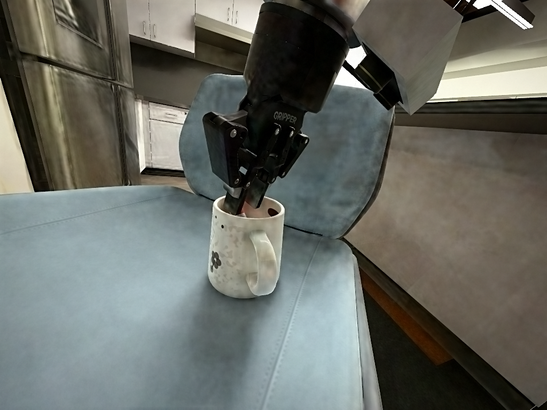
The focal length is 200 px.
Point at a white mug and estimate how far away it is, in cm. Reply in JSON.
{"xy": [243, 241], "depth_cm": 20.8}
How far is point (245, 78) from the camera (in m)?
0.16
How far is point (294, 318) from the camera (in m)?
0.20
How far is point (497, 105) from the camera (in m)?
0.51
